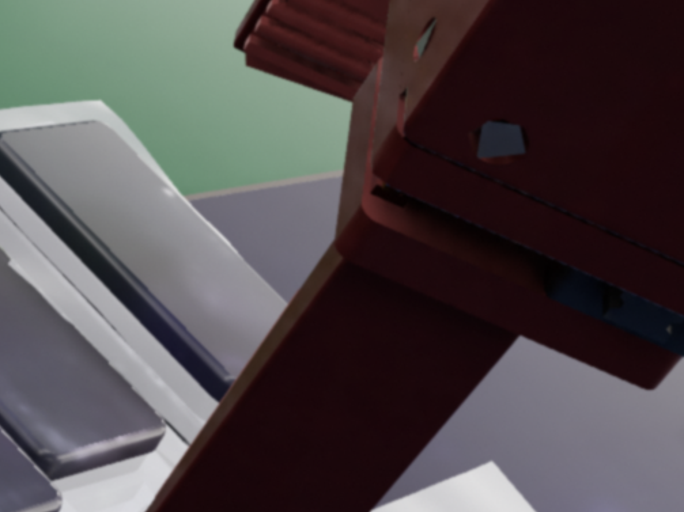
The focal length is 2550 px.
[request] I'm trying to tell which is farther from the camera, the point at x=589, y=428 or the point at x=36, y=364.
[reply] the point at x=589, y=428
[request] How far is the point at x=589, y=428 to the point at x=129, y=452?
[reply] 12.5 inches
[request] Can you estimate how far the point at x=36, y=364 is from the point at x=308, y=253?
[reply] 10.8 inches
